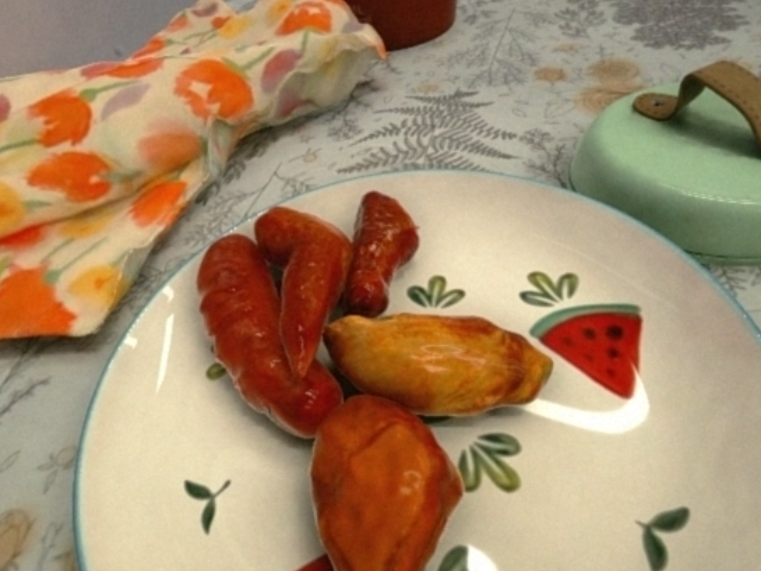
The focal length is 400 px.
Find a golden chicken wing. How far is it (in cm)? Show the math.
Position in the image: (414, 360)
Opposite edges: (332, 360), (552, 370)
Size in the image = sqrt((552 - 332)**2 + (370 - 360)**2) = 220 px
True size ~ 6.6 cm
Distance from the camera = focal length * true size / size in the image = 400 * 6.6 / 220 = 12.0 cm
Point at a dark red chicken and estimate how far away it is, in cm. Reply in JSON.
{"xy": [388, 249], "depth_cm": 15.3}
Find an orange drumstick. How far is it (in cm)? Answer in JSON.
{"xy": [394, 493], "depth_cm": 9.0}
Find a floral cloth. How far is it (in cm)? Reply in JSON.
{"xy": [37, 208], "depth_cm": 21.2}
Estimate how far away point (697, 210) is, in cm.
15.0
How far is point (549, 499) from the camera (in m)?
0.11
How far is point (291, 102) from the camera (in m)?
0.26
